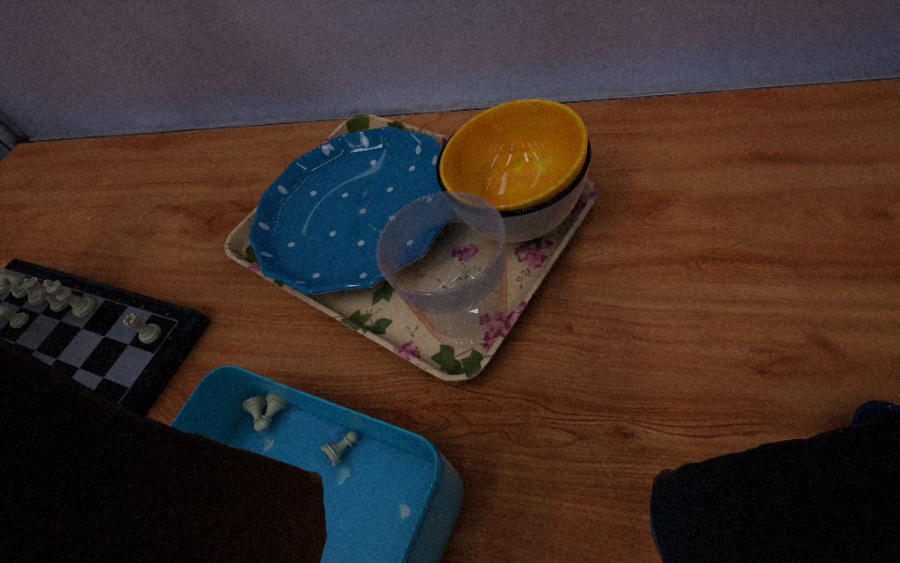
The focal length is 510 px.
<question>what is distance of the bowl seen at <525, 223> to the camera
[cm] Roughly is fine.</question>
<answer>36 centimetres.</answer>
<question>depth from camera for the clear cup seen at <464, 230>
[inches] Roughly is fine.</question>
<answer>14 inches.</answer>
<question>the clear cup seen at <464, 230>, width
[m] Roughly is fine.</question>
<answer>0.08 metres.</answer>
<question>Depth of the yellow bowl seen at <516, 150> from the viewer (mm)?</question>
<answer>427 millimetres.</answer>
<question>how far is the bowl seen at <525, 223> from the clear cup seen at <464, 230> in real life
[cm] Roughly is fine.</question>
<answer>4 centimetres.</answer>
